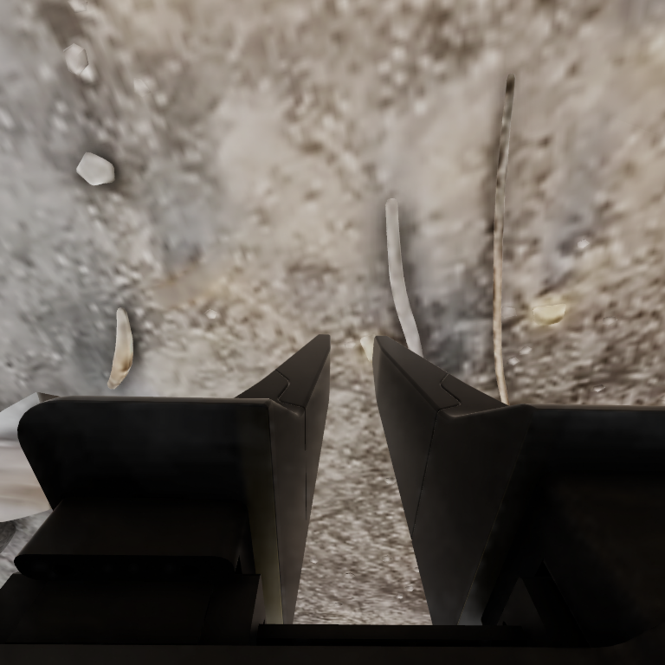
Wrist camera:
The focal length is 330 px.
The range from the camera to the bent grey twig @ (398, 288) is 14.1 centimetres.
The depth of the point at (185, 358) is 17.0 centimetres.
From the viewpoint of this photo, the short cream twig @ (123, 356) is 16.4 centimetres away.
Comparing the pale flat pebble @ (105, 172) and the point at (584, 410), the smaller distance from the camera belongs to the point at (584, 410).
The camera sees the long thin brown twig @ (500, 218) at a depth of 12.9 centimetres.
The distance between the lens and the point at (140, 297) is 15.6 centimetres.
From where the picture was taken, the point at (597, 378) is about 16.1 centimetres away.
The z-distance from the camera to the point at (577, 235) is 13.3 centimetres.
